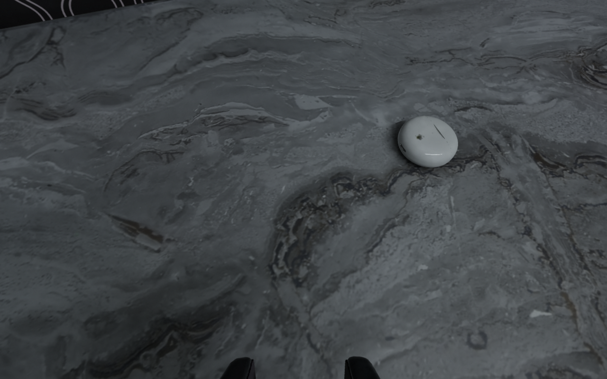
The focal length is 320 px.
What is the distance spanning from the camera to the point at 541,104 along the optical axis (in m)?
0.322

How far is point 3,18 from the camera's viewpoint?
36.1cm

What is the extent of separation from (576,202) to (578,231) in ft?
0.093

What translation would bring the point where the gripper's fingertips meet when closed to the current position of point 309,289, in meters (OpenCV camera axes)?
(0.005, 0.015, 0.121)

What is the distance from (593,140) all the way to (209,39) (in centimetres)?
39.8

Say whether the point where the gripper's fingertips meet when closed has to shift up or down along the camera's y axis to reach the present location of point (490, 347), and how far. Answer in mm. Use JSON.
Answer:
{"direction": "down", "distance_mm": 48}

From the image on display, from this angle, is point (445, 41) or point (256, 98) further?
point (445, 41)

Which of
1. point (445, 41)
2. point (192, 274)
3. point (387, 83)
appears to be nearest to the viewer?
point (192, 274)

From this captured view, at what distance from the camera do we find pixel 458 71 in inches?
13.42

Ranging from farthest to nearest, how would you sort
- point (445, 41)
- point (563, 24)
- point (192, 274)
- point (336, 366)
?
1. point (563, 24)
2. point (445, 41)
3. point (192, 274)
4. point (336, 366)

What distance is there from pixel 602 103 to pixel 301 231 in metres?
0.344

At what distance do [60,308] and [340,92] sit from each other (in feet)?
0.918

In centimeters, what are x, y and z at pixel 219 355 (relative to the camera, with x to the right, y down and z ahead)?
(-5.1, 10.0, 19.0)

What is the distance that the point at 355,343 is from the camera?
7.80 inches

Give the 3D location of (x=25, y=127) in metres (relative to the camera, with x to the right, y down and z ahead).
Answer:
(-0.236, -0.053, 0.270)

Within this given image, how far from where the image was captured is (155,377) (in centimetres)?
18.3

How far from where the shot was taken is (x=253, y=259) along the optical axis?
22.2 centimetres

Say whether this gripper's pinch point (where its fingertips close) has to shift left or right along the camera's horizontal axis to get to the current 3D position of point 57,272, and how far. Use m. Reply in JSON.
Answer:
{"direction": "left", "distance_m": 0.162}

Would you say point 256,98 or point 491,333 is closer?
point 491,333

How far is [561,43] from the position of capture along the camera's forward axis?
14.89 inches

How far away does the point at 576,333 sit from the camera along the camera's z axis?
209 mm

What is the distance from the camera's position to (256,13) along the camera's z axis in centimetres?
37.6

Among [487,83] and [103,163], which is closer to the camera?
[103,163]

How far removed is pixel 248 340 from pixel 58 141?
0.227m

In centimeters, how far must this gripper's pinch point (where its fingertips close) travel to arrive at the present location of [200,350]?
12.5

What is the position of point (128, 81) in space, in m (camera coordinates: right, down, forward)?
(-0.169, -0.104, 0.306)

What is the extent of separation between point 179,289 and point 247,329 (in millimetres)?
52
